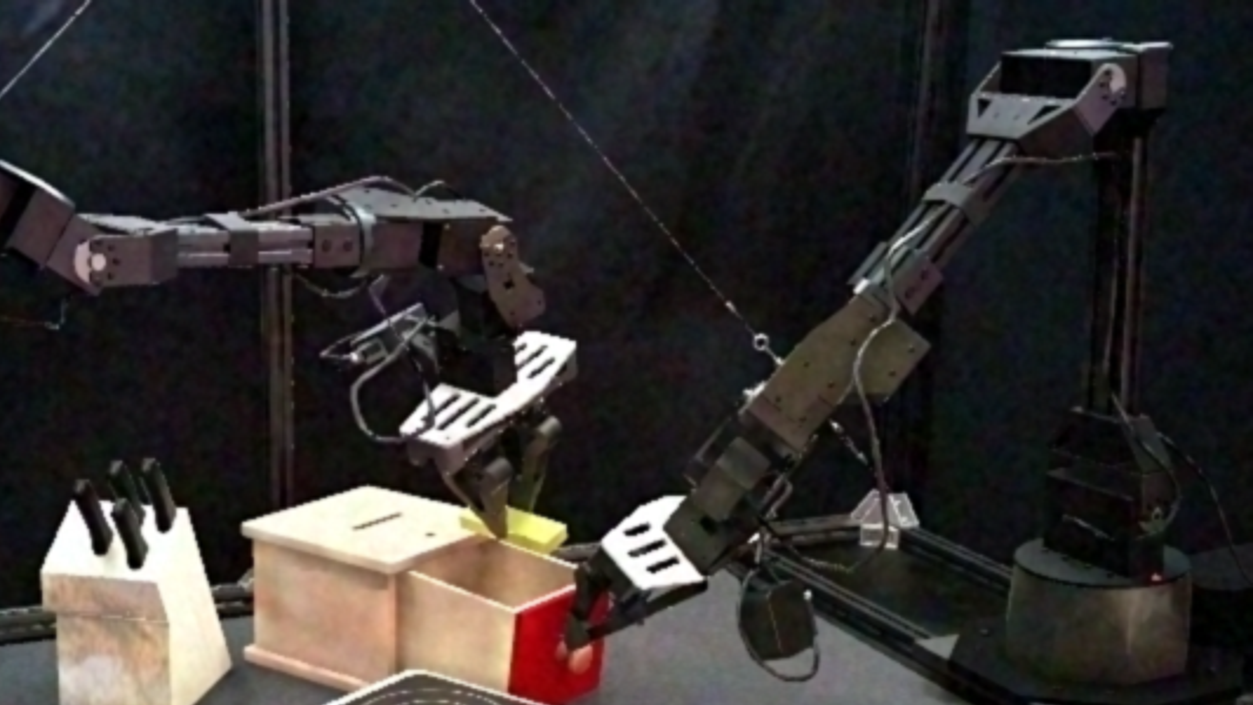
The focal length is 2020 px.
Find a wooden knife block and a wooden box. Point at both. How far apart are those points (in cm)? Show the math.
Wooden knife block: pixel (151, 619), depth: about 140.8 cm
Wooden box: pixel (302, 623), depth: about 152.0 cm
Difference across the image: about 9.4 cm
Depth difference = 152.0 - 140.8 = 11.2 cm
Total distance = sqrt(difference across the image^2 + depth difference^2) = sqrt(9.4^2 + 11.2^2) = 14.6 cm
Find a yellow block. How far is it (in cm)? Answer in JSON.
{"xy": [530, 525], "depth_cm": 145.0}
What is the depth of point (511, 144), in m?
1.687
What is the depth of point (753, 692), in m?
1.519
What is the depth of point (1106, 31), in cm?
163.4
